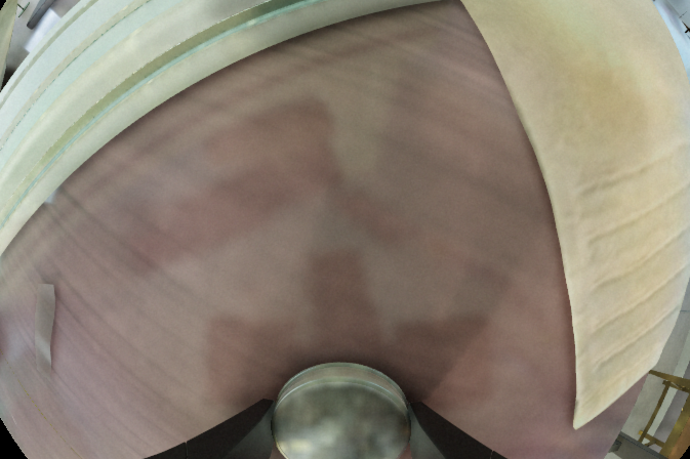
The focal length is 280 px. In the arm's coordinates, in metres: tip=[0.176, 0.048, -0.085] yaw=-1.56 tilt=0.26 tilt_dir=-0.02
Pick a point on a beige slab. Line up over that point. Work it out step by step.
Beige slab: pixel (576, 63)
Going straight down, the gripper lands at: (348, 405)
Offset right in the image ≈ 0.117 m
Offset up in the image ≈ 0.143 m
Image right, in the arm's axes = (cos(yaw), sin(yaw)) = (cos(-1.56), sin(-1.56)) = (0.011, -1.000)
Image up, in the arm's axes = (-sin(yaw), cos(yaw)) = (1.000, 0.011)
Move = offset right * image right + offset up * image up = 0.117 * (0.011, -1.000) + 0.143 * (1.000, 0.011) = (0.144, -0.115) m
Target = tip + move = (0.176, 0.048) + (0.144, -0.115) = (0.320, -0.067) m
Length of the move = sqrt(0.144^2 + (-0.115)^2) = 0.184 m
Lined up before the move (within 0.02 m)? 0.184 >= 0.02, so no
